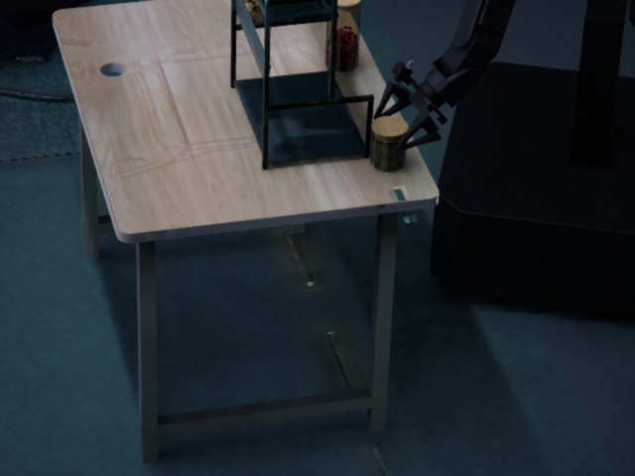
Query: Now find how far the point at x=219, y=157 is from the point at x=139, y=148. [cm]
Result: 15
Query: Now find how far the point at x=388, y=107 is from the point at x=482, y=251. [cm]
Result: 50
Query: Now find how far the point at x=397, y=126 is from the point at x=115, y=115. [cm]
Result: 55
Query: How far off is the point at x=388, y=107 from whoever took this picture (cm)?
Result: 462
Query: Report the depth value at the point at x=219, y=157. [cm]
Result: 447
